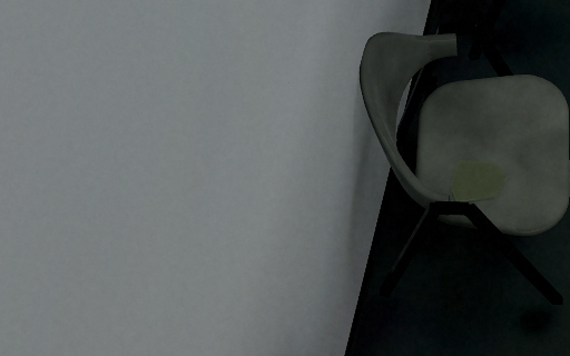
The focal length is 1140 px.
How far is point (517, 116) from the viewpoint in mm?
2836

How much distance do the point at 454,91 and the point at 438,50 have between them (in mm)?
140

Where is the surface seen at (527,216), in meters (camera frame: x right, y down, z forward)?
(0.573, 0.091, 2.706)

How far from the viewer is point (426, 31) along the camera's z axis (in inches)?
134.79

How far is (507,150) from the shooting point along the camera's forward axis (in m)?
2.795

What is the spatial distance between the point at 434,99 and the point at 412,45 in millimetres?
213

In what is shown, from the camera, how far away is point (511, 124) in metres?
2.828

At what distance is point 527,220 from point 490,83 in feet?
1.285

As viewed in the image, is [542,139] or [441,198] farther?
[542,139]

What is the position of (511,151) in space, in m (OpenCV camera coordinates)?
(0.553, -0.064, 2.792)

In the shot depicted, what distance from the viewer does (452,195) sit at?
9.051 ft

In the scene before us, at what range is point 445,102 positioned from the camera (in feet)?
9.455

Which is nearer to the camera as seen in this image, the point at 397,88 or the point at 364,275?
the point at 397,88

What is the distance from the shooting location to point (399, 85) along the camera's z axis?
2.747m

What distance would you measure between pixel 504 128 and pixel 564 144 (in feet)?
0.491

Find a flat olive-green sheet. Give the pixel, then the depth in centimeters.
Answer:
(468, 189), 275.0 centimeters

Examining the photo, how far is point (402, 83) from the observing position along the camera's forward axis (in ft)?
9.079

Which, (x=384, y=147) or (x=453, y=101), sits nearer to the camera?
(x=384, y=147)
